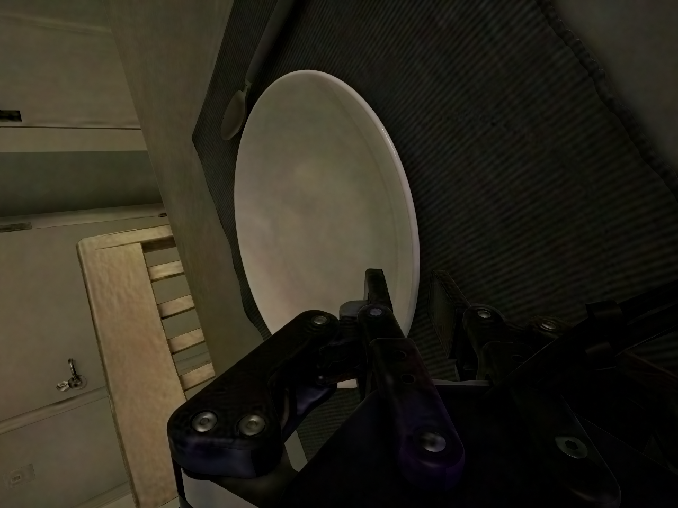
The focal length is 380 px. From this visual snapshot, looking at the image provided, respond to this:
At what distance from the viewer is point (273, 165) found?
27.8 cm

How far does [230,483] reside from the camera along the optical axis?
7.5cm

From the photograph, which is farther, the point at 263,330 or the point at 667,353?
the point at 263,330

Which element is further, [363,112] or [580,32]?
[363,112]

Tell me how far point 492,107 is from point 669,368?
4.36 inches

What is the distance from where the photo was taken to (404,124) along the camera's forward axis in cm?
18.9

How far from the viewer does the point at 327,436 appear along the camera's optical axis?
0.31m

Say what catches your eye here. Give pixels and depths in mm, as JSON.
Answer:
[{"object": "chair", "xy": [135, 320], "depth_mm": 598}, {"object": "spoon", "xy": [238, 107], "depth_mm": 325}]

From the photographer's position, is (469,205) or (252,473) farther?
(469,205)

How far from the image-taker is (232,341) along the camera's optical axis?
1.504 ft

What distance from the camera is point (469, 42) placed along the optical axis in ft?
0.51

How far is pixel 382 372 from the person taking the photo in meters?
0.09

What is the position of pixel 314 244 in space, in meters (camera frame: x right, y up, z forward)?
(-0.016, 0.006, 0.253)

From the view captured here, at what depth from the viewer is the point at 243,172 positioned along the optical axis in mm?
296

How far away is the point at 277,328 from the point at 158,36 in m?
0.42

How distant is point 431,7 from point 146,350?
599mm

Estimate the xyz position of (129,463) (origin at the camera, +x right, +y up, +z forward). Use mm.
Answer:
(-285, -285, 510)

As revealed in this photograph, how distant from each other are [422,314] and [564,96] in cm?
11.8
